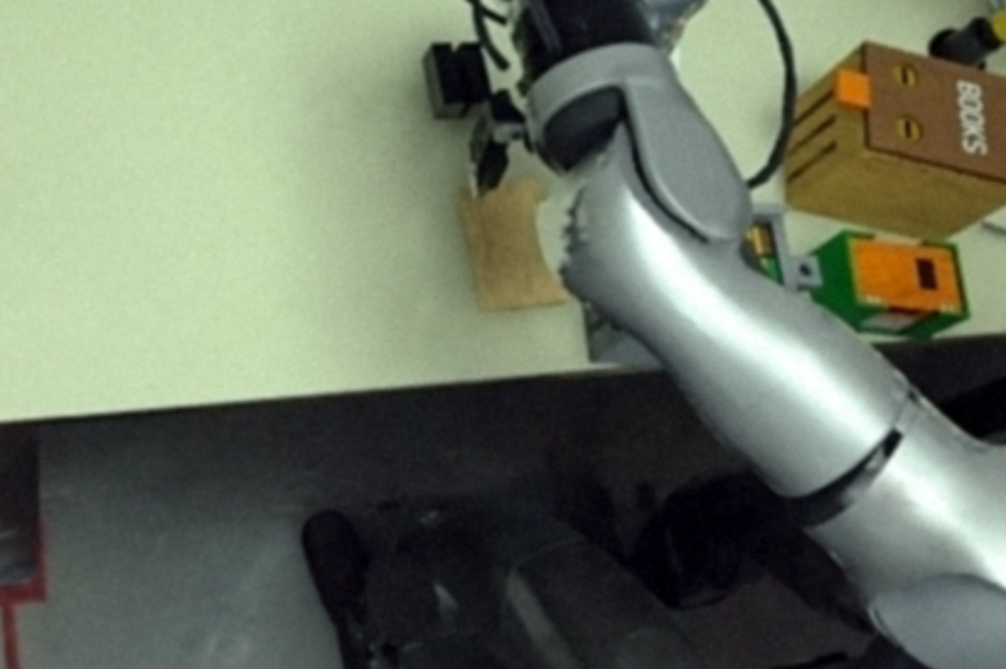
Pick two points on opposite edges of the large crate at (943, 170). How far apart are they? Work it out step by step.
Actual size ≈ 12.1 cm
Edges: (896, 233), (937, 59)
Apparent size = √((937 - 896)² + (233 - 59)²) = 179 px
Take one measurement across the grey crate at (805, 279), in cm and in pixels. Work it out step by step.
Actual size ≈ 6.0 cm
Edges: (762, 201), (809, 292)
Apparent size = √((809 - 762)² + (292 - 201)²) = 102 px
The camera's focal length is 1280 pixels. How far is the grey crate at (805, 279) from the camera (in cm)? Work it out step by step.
Distance = focal length · actual size / apparent size = 1280 · 6.0 / 102 = 75.3 cm
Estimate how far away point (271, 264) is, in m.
0.742
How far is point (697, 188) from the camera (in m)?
0.480
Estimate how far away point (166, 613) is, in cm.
138.6
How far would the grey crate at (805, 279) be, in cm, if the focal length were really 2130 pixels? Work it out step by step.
Distance = focal length · actual size / apparent size = 2130 · 6.0 / 102 = 125.3 cm
